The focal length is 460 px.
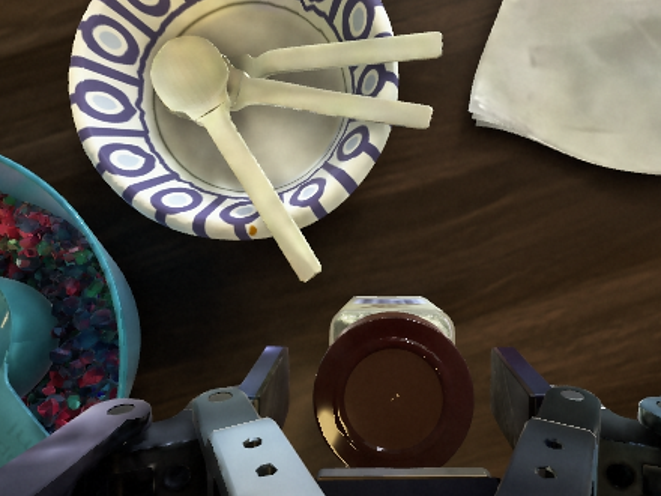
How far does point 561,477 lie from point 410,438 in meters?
0.062

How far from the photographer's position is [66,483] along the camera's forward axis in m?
0.084

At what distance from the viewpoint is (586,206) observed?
8.73 inches

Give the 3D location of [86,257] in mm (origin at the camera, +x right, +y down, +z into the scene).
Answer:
(-107, 4, 217)

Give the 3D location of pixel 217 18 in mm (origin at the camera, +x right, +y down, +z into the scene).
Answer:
(-58, -123, 245)

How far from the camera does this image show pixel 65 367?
214mm

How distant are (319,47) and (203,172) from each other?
0.088 meters

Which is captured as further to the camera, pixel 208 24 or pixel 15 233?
pixel 208 24

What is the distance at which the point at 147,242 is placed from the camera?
0.818 ft

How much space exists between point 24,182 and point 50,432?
0.104 metres

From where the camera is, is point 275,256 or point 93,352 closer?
point 93,352

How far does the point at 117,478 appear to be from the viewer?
0.101 meters

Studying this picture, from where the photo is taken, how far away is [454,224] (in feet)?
0.754

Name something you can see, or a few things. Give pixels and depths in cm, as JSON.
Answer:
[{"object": "utensils", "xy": [199, 66], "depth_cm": 23.3}, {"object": "white napkin", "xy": [613, 56], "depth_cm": 21.2}]

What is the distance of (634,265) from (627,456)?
6.33 inches

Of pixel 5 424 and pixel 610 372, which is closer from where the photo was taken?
pixel 5 424

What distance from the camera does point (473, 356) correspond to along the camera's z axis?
226 millimetres

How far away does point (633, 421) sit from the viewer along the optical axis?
0.099m
